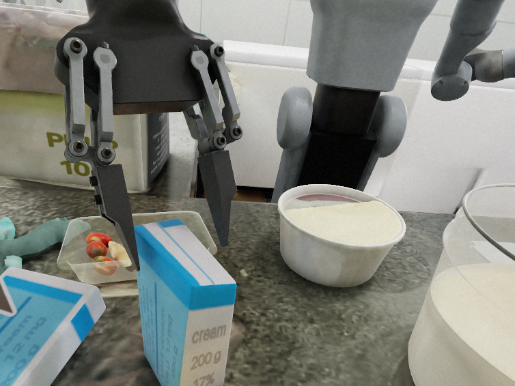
the small white cup at (324, 247) est. width: 4.9 inches.
